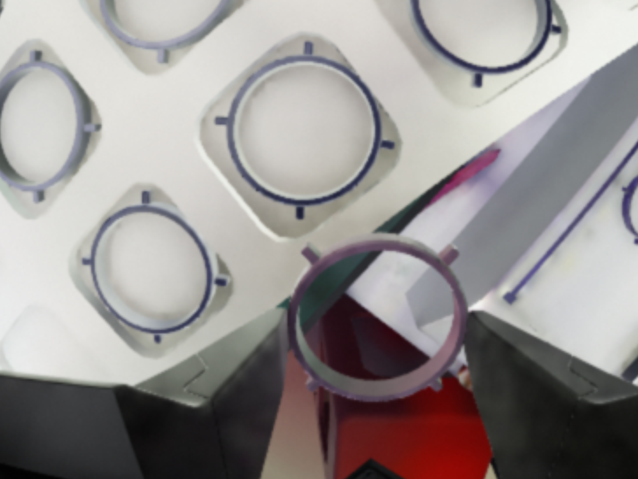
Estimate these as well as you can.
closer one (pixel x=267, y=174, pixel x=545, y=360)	Pixel x=545, y=360
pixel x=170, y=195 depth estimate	5.4 in
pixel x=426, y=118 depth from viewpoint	5.0 in
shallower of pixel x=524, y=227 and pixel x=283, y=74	Pixel x=283, y=74
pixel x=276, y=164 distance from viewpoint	5.5 in
